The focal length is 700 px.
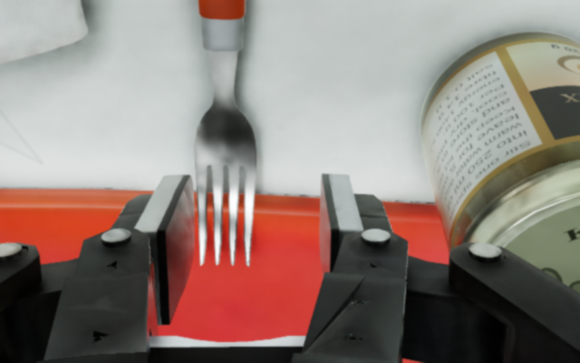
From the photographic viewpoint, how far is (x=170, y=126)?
27.0cm

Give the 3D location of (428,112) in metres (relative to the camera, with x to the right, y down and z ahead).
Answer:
(0.050, -0.025, 0.251)

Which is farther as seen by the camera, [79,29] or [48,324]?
[79,29]

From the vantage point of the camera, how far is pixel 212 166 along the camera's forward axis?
27.5 centimetres

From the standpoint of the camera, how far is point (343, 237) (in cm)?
13.3

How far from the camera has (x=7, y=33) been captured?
21.8 centimetres

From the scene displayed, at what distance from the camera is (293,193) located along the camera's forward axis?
0.291m

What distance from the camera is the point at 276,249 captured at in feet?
0.967

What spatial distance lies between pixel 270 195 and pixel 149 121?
58mm

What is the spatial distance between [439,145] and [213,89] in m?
0.083

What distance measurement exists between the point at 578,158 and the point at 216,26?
0.399 ft

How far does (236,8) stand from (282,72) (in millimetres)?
35

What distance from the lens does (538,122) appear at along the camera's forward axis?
0.656 feet

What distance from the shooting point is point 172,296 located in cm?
14.3

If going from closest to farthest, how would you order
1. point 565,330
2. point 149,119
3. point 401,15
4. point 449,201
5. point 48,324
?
1. point 565,330
2. point 48,324
3. point 449,201
4. point 401,15
5. point 149,119

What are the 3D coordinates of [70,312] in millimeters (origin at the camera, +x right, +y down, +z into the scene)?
(-29, 17, 93)

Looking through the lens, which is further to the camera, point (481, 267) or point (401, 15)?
point (401, 15)
